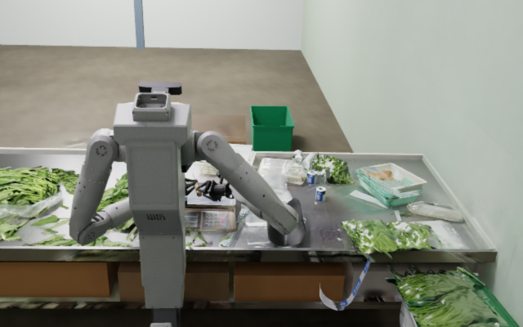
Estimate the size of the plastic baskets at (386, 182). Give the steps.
True size ≈ 36.3 cm
Endpoints: (359, 168), (415, 198)
Size in pixels = √((415 − 359)² + (198 − 168)²) = 64 px
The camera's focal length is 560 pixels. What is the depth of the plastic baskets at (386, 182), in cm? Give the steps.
Distance = focal length × true size / size in pixels = 560 × 36.3 / 64 = 317.6 cm
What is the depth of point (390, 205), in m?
3.16
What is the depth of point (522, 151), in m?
2.53
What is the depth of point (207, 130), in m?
4.62
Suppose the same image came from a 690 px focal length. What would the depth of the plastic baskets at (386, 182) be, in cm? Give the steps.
Distance = focal length × true size / size in pixels = 690 × 36.3 / 64 = 391.4 cm
